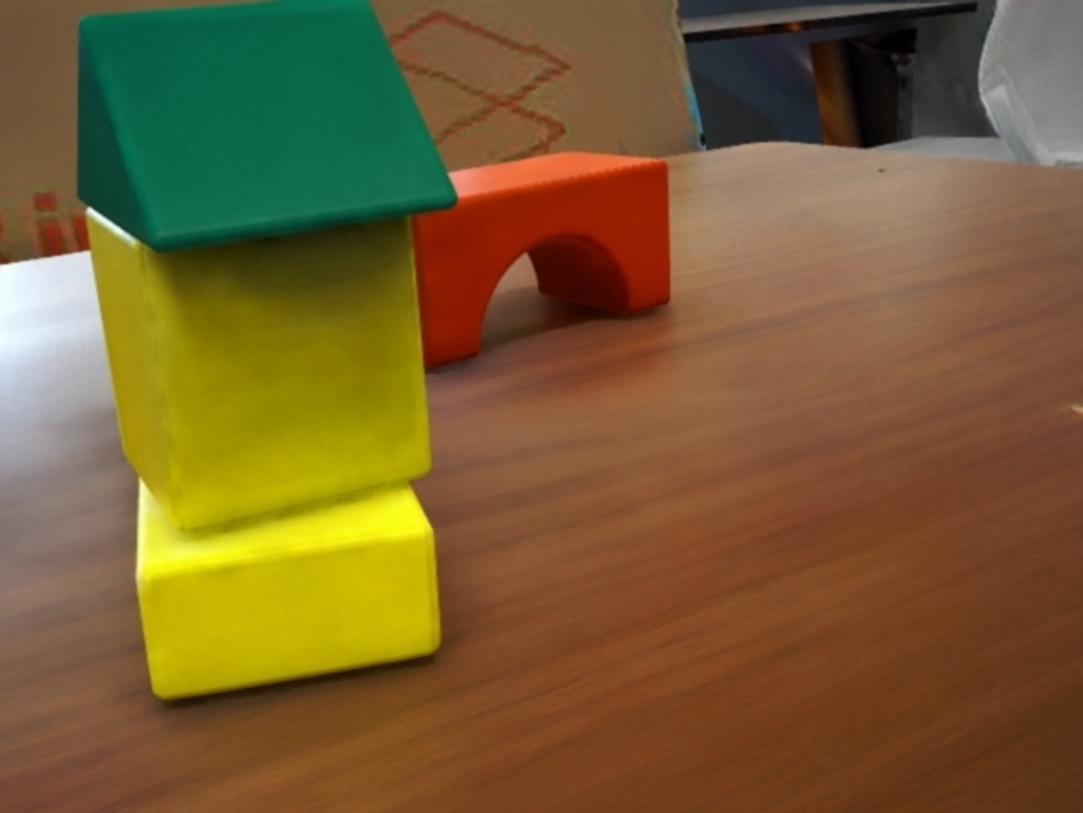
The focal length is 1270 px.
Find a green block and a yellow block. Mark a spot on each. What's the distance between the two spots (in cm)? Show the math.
Green block: pixel (234, 87), depth ≈ 11.9 cm
Yellow block: pixel (190, 591), depth ≈ 12.2 cm
Offset in the image plane ≈ 4.8 cm
Depth offset = 12.2 - 11.9 = 0.3 cm
Distance = sqrt(offset in the image plane^2 + depth offset^2) = sqrt(4.8^2 + 0.3^2) = 4.8 cm
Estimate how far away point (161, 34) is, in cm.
12.0
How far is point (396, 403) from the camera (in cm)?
13.3
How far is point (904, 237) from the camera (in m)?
0.305
